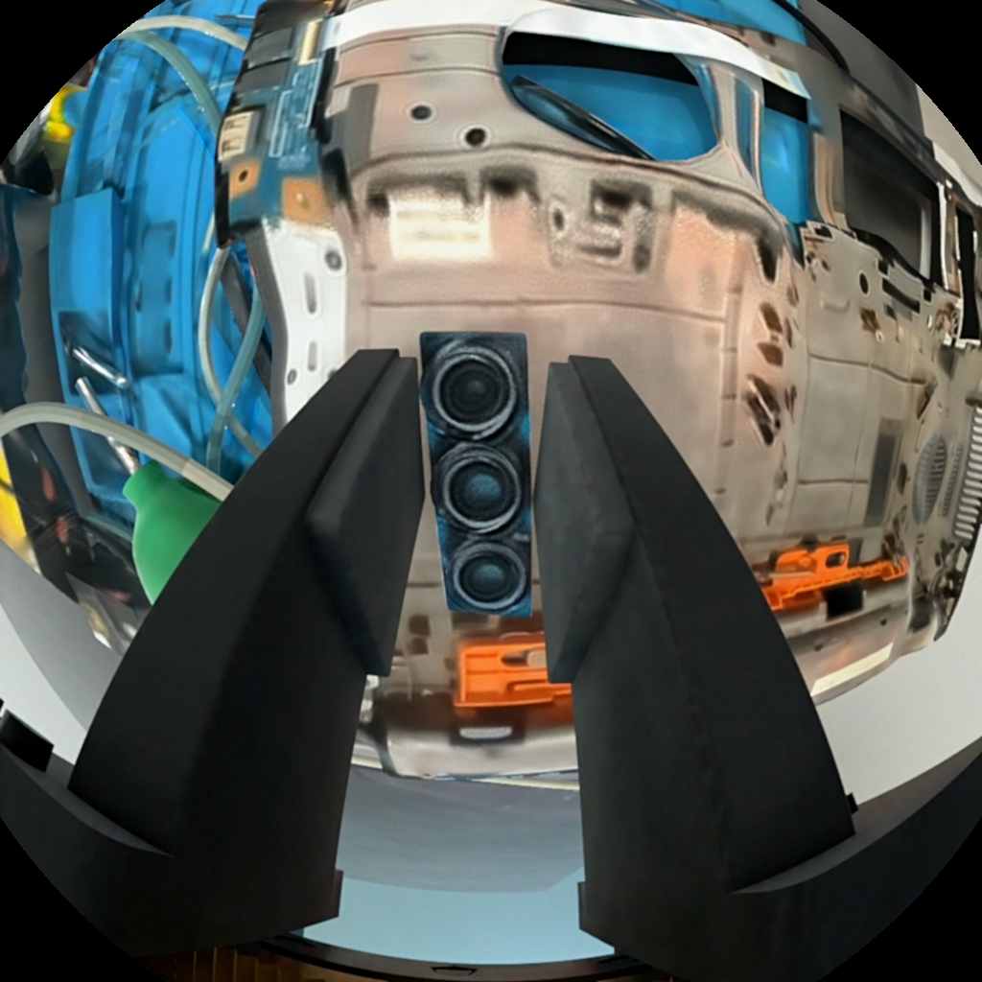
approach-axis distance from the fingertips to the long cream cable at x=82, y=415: 1.3cm
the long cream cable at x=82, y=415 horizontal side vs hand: left
